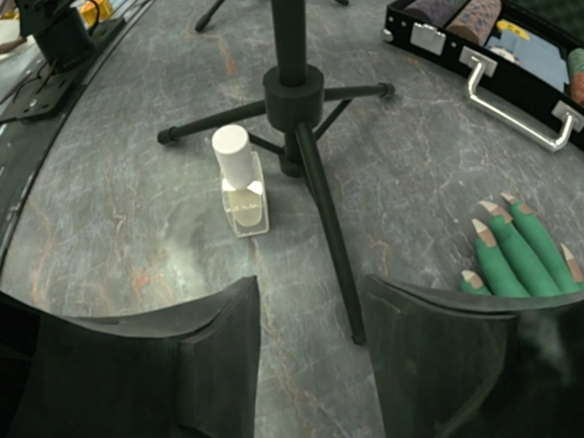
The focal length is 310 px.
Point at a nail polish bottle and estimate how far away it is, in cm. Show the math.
Pixel: (252, 209)
Opposite edges: (222, 198), (265, 191)
Apparent span = √((265 − 222)² + (198 − 191)²) = 44 px
Actual span ≈ 2.1 cm
Distance = focal length × actual span / apparent span = 310 × 2.1 / 44 = 14.8 cm
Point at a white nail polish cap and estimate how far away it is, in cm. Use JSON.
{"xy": [231, 155], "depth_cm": 12.2}
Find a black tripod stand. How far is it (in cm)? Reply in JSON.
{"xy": [298, 79], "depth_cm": 12.3}
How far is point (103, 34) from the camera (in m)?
0.310
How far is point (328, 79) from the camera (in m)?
0.245
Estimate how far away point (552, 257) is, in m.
0.129
